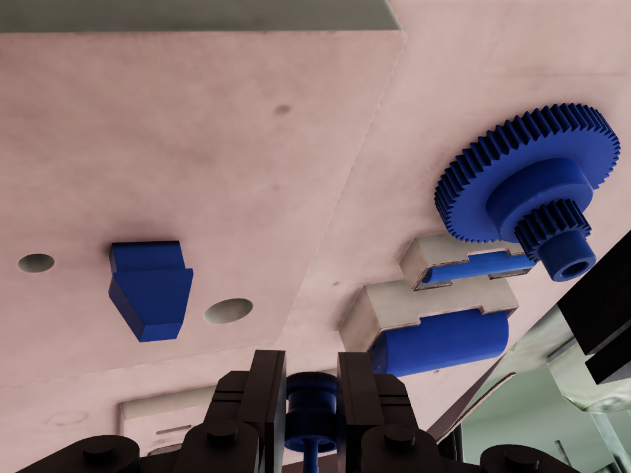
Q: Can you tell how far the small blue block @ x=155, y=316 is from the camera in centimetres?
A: 17 centimeters
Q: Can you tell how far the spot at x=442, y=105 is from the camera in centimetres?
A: 20 centimeters
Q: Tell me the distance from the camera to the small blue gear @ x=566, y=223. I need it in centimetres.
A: 22 centimeters
